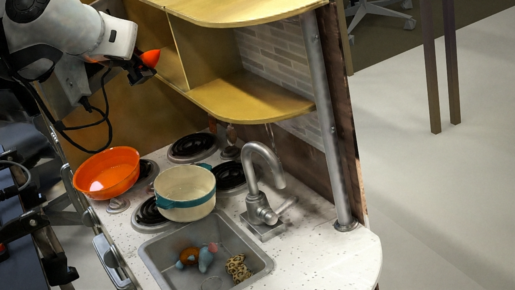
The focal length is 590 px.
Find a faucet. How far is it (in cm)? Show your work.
Location: (252, 214)
Opposite edges: (245, 196), (272, 238)
Span in the image = √((272 - 245)² + (238 - 196)²) = 50 px
Real span ≈ 9.0 cm
Depth = focal length × real span / span in the image = 590 × 9.0 / 50 = 106.2 cm
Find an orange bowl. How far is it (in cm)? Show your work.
Location: (114, 178)
Opposite edges: (76, 188), (139, 159)
Span in the image = √((139 - 76)² + (188 - 159)²) = 69 px
Real span ≈ 15.2 cm
Depth = focal length × real span / span in the image = 590 × 15.2 / 69 = 130.0 cm
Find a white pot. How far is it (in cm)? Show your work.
Location: (197, 188)
Opposite edges: (155, 196), (215, 190)
Span in the image = √((215 - 155)² + (196 - 190)²) = 60 px
Real span ≈ 11.8 cm
Depth = focal length × real span / span in the image = 590 × 11.8 / 60 = 116.0 cm
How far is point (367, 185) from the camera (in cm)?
216.3
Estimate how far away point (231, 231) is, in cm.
114.2
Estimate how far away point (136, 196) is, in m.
1.328
